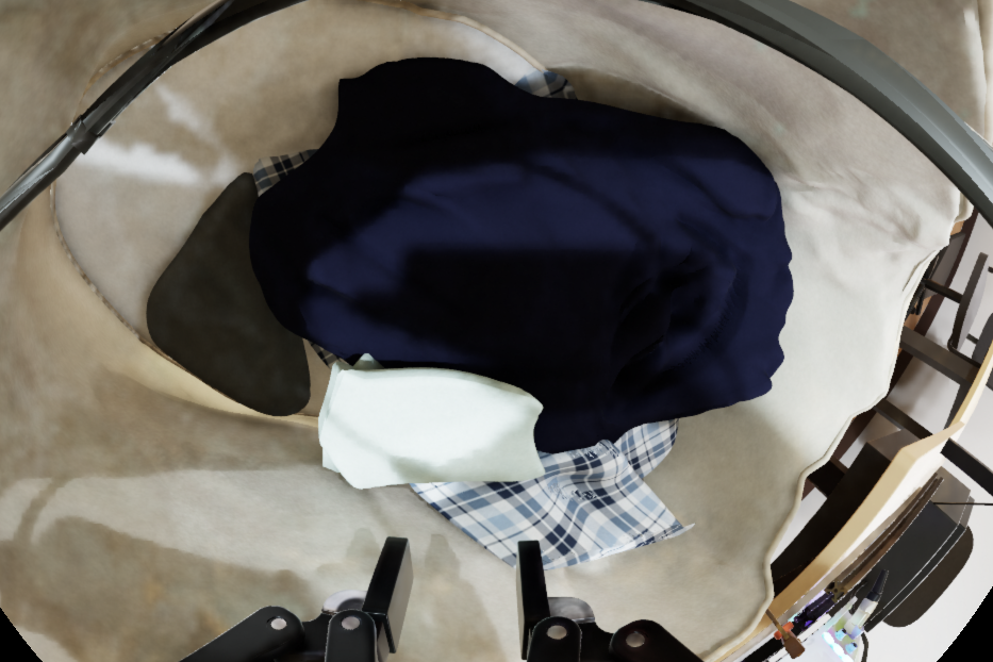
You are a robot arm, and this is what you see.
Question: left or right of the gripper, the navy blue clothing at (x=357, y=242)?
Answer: Left, as far as I can tell.

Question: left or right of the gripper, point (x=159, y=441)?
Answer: Left, as far as I can tell.

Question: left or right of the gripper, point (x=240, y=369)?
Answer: Left, as far as I can tell.

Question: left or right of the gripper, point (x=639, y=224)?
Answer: Right, as far as I can tell.

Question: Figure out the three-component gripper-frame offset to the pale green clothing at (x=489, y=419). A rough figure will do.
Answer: Estimate: 0.01 metres to the right, 0.03 metres up and 0.06 metres forward.

